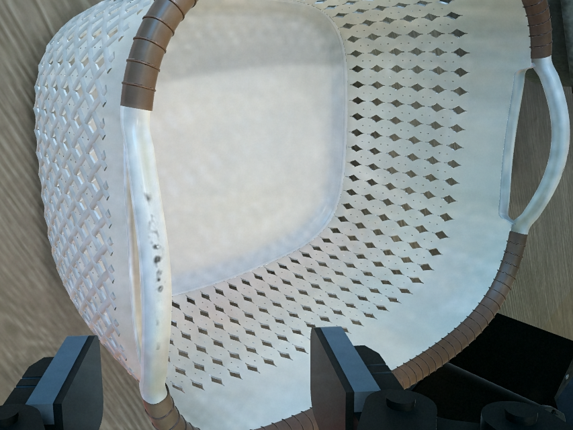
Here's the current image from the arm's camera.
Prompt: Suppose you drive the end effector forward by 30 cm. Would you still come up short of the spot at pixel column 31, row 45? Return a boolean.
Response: false

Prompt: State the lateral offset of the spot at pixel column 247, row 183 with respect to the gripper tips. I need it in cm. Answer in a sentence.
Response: The left-right offset of the spot at pixel column 247, row 183 with respect to the end effector is 2.9 cm to the right.

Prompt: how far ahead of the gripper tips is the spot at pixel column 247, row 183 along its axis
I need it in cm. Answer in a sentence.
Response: Along where the gripper points, the separation between its tips and the spot at pixel column 247, row 183 is 30.6 cm.

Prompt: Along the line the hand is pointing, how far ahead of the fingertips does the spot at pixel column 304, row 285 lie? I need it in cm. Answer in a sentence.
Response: Ignoring sideways offset, the spot at pixel column 304, row 285 is ahead of the fingertips along the tool axis by 29.0 cm.

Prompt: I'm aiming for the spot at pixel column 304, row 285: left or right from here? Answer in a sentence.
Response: The side of the gripper that the spot at pixel column 304, row 285 is on is the right.

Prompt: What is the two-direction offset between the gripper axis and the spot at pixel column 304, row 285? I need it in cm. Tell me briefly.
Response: You'd move 6.9 cm to the right and 6.7 cm down.

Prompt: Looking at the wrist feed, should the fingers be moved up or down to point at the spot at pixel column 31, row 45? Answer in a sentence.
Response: In the wrist camera image, pointing straight at the spot at pixel column 31, row 45 requires the gripper to move up.

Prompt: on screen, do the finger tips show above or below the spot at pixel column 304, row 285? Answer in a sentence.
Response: In the picture, the finger tips are below the spot at pixel column 304, row 285.

